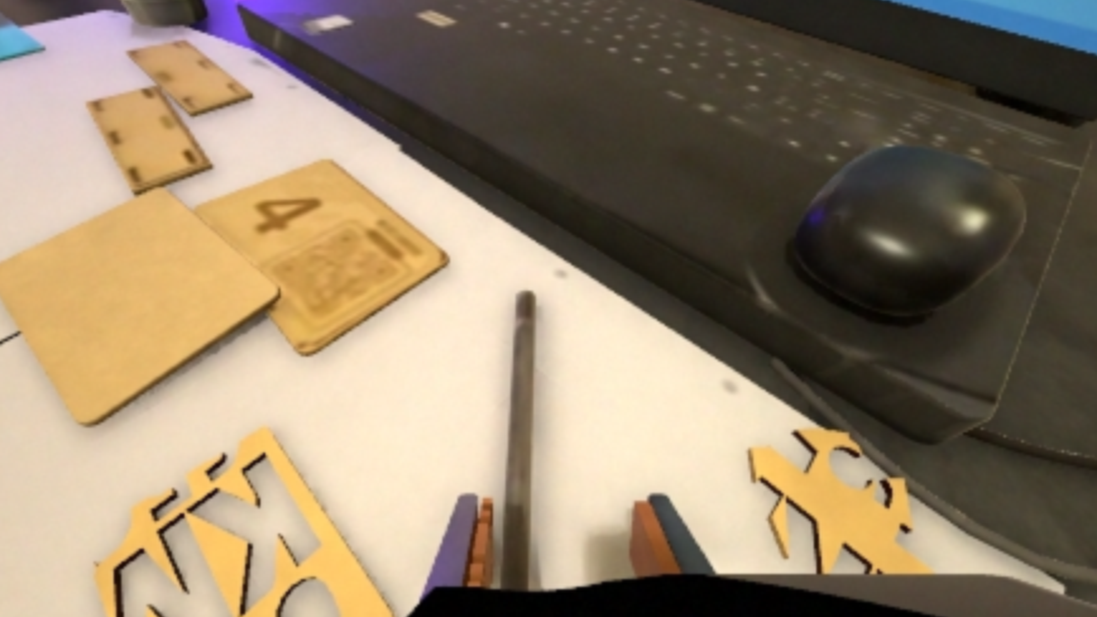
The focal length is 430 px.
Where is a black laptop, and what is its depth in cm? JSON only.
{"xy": [668, 127], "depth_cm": 21.4}
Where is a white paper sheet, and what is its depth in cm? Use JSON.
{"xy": [39, 160], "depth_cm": 21.1}
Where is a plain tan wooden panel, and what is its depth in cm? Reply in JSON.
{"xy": [92, 304], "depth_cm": 15.8}
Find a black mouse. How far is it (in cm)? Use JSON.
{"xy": [951, 206], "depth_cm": 12.9}
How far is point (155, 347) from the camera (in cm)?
14.8
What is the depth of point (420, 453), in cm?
13.5
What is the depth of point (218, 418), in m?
0.139
